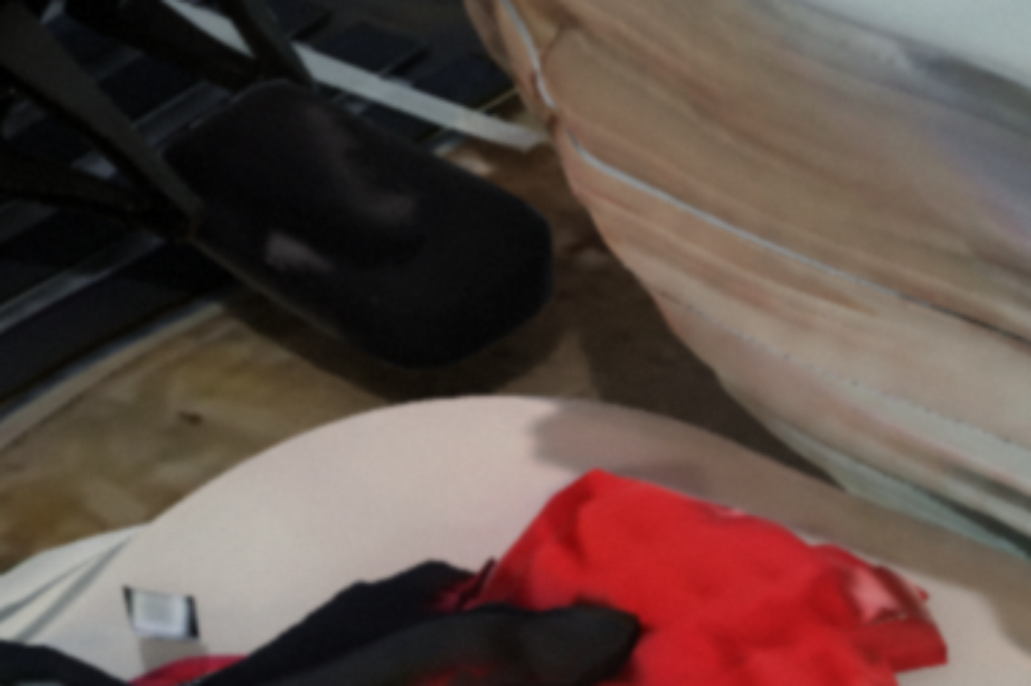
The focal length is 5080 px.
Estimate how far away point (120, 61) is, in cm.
149.3
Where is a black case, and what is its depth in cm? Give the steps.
Position in the image: (427, 269)
Edge pixels: (171, 137), (529, 319)
Size in pixels = sqrt((529 - 171)**2 + (319 - 137)**2) = 402 px
True size ~ 11.3 cm
Distance from the camera = focal length * true size / size in pixels = 5080 * 11.3 / 402 = 142.8 cm
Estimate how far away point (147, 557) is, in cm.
123.1
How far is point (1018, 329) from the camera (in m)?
1.122
